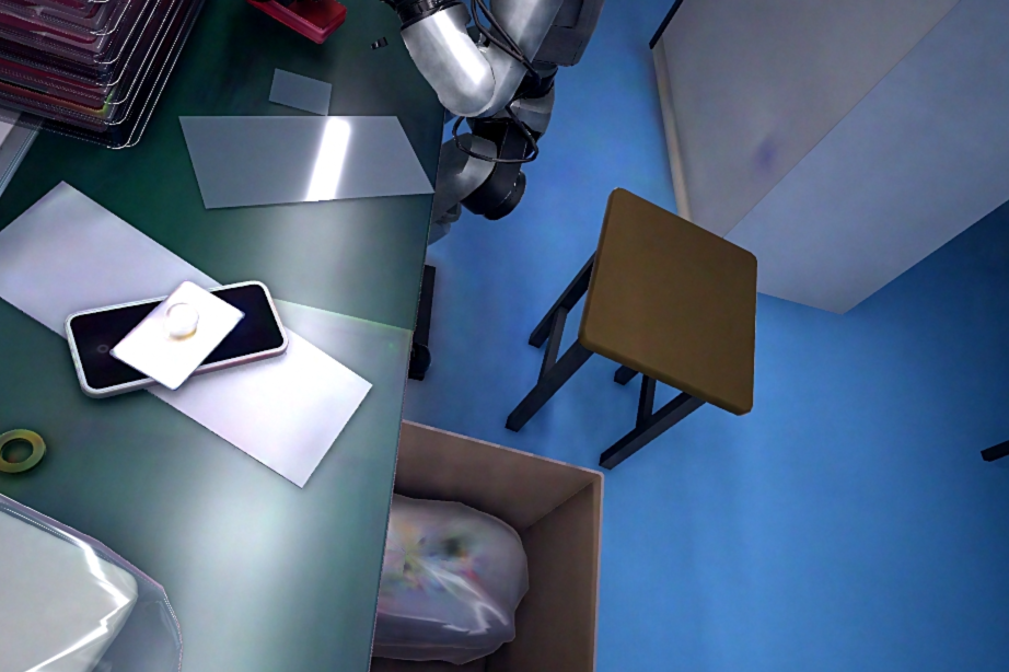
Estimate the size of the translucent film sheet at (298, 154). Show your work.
Physical span ≈ 23.2 cm
Edges: (192, 162), (412, 147)
Span in pixels = √((412 − 192)² + (162 − 147)²) = 221 px
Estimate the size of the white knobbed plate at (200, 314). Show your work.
Physical span ≈ 9.0 cm
Edges: (141, 373), (213, 294)
Span in pixels = √((213 − 141)² + (373 − 294)²) = 107 px
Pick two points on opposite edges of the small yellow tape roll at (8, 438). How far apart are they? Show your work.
Physical span ≈ 3.3 cm
Edges: (16, 430), (16, 474)
Span in pixels = 474 − 430 = 44 px
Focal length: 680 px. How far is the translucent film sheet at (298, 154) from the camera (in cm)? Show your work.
Depth = focal length × physical span ÷ span in pixels = 680 × 23.2 ÷ 221 = 71.4 cm
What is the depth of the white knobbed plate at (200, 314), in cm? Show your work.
Depth = focal length × physical span ÷ span in pixels = 680 × 9.0 ÷ 107 = 57.2 cm
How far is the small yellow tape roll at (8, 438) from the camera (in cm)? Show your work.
Depth = focal length × physical span ÷ span in pixels = 680 × 3.3 ÷ 44 = 51.0 cm
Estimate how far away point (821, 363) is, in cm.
207.2
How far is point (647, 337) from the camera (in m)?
1.171
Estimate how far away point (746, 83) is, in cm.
192.7
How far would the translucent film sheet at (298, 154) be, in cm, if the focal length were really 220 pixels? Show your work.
Depth = focal length × physical span ÷ span in pixels = 220 × 23.2 ÷ 221 = 23.1 cm
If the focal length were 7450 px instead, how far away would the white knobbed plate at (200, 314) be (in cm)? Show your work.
Depth = focal length × physical span ÷ span in pixels = 7450 × 9.0 ÷ 107 = 626.6 cm
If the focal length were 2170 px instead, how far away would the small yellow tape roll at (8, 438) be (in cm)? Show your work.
Depth = focal length × physical span ÷ span in pixels = 2170 × 3.3 ÷ 44 = 162.8 cm
